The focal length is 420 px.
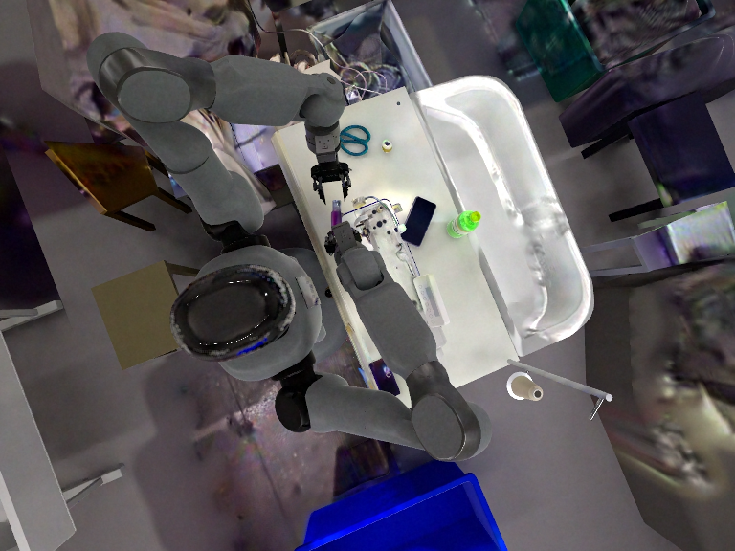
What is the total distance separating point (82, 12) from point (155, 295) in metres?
1.067

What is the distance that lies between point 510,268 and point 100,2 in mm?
1830

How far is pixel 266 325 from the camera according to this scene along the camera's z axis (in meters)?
0.563

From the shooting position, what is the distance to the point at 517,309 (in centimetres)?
168.6

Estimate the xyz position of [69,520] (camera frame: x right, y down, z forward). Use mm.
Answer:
(-1090, 897, 1519)

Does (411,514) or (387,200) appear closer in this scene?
(387,200)

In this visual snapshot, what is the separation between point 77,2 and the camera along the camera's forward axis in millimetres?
1537

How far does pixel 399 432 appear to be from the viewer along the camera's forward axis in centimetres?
72.7

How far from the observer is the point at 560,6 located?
194.5cm

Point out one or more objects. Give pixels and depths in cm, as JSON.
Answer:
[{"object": "teal handled scissors", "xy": [365, 144], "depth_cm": 144.5}, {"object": "dark smartphone", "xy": [415, 237], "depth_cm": 143.7}, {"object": "wooden stool", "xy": [155, 291], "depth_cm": 166.3}, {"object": "green plastic bottle", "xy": [456, 228], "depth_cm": 133.9}]

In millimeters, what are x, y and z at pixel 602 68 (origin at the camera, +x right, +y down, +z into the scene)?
(1064, -938, 1882)

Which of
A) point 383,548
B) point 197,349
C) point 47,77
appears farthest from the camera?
point 383,548

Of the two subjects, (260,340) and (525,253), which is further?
(525,253)

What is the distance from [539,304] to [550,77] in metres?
1.345

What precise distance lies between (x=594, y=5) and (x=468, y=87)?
926 mm

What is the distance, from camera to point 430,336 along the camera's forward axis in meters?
0.743

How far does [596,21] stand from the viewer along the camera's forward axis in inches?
74.18

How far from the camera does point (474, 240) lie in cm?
148.0
